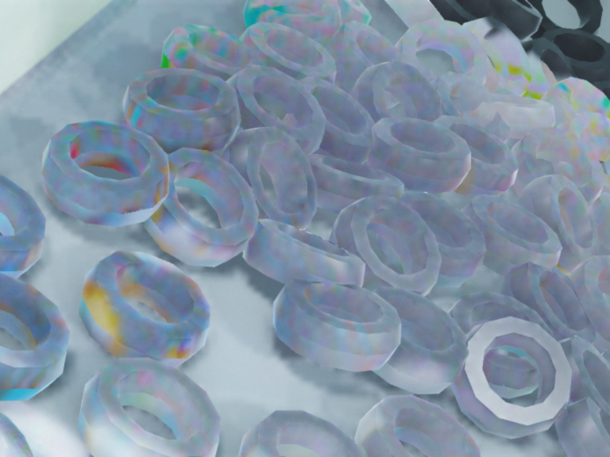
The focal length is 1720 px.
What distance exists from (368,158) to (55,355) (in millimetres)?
173

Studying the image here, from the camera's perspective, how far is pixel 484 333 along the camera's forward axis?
1.557 ft

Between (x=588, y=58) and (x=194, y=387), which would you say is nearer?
(x=194, y=387)

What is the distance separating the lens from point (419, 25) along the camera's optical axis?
2.013 feet

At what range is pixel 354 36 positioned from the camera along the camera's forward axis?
58.8 cm

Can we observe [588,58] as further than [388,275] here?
Yes

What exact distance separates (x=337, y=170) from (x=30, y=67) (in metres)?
0.10

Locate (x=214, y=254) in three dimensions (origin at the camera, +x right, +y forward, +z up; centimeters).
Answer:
(-2.4, 46.0, -0.7)

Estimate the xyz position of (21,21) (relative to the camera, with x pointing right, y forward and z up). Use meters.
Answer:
(-0.075, 0.453, 0.055)

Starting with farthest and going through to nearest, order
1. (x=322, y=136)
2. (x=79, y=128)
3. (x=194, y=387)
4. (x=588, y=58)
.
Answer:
(x=588, y=58)
(x=322, y=136)
(x=79, y=128)
(x=194, y=387)

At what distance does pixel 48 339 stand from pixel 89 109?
4.88 inches

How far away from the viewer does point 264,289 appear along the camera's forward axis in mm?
479

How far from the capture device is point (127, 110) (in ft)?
1.60

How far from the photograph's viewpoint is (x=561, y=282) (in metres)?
0.53

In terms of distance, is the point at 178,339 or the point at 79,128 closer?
the point at 178,339

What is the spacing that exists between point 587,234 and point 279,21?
12.5 cm

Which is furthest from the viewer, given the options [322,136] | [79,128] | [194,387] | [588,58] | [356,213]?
[588,58]

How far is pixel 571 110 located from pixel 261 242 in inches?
7.57

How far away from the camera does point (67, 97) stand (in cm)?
50.5

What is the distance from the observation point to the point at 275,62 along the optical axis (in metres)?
0.55

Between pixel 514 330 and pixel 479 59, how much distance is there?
161 millimetres

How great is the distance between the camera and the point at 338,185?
0.51 meters

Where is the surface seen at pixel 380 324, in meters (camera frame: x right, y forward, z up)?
(0.020, 0.444, -0.025)
